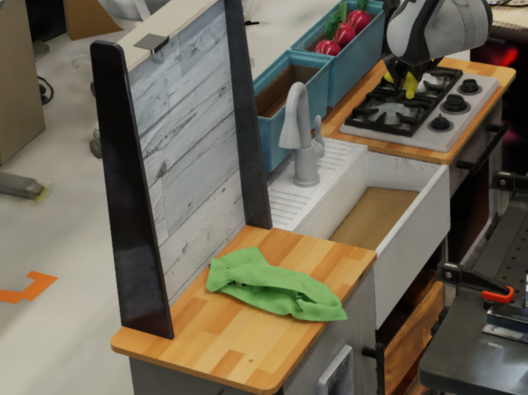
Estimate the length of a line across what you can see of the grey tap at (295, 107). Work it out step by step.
Real size ≈ 11.6 cm
Edges: (295, 82), (295, 148)
Size in the image = 148 - 82 = 66 px
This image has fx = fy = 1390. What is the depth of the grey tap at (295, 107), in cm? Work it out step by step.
Depth = focal length × real size / size in the image = 1390 × 11.6 / 66 = 244.3 cm
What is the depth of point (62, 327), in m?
3.180
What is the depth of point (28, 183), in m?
3.696
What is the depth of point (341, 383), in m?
2.328
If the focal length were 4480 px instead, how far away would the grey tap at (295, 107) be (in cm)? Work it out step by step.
Depth = focal length × real size / size in the image = 4480 × 11.6 / 66 = 787.4 cm
